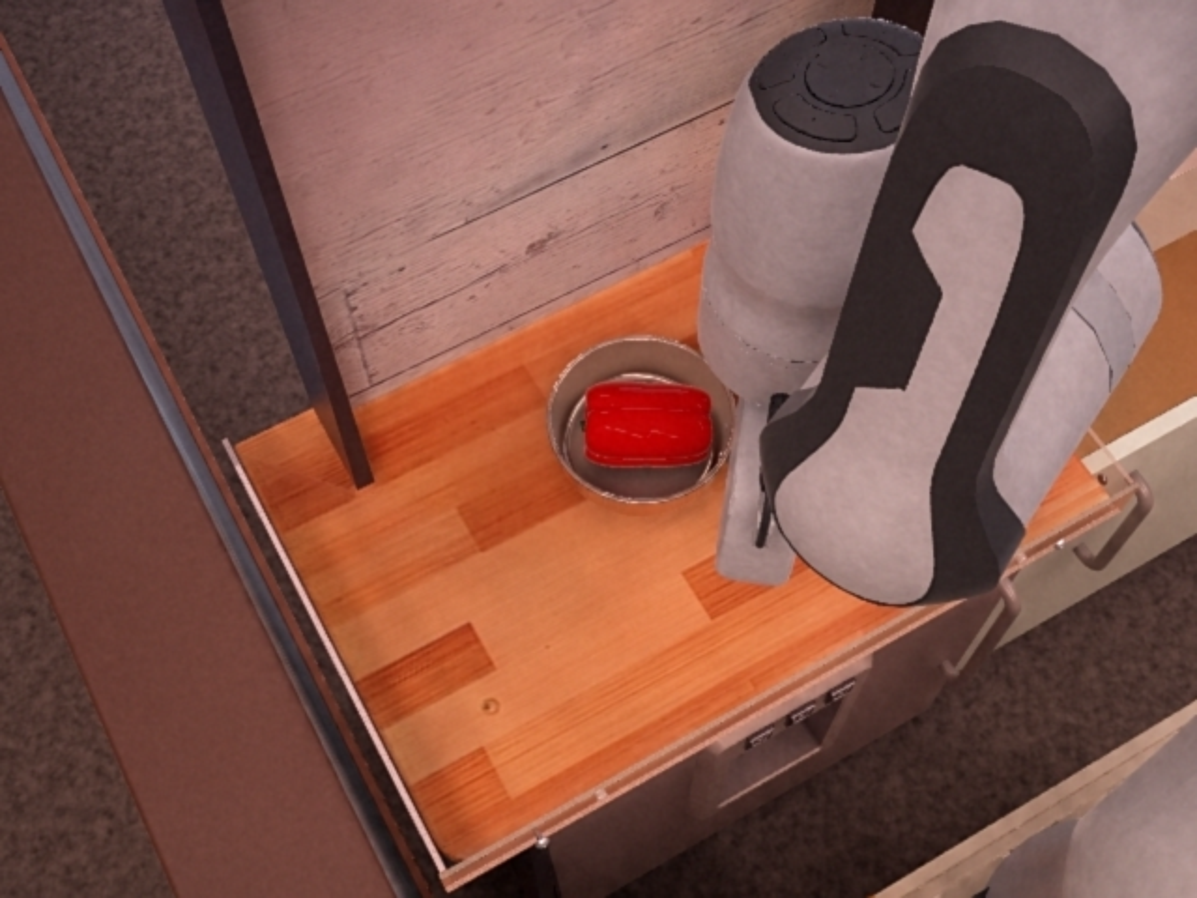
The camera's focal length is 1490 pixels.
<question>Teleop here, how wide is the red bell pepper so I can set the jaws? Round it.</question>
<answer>4 centimetres or so.</answer>
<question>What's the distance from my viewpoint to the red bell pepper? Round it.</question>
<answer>Maybe 78 centimetres.</answer>
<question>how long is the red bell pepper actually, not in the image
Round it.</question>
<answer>7 centimetres, roughly.</answer>
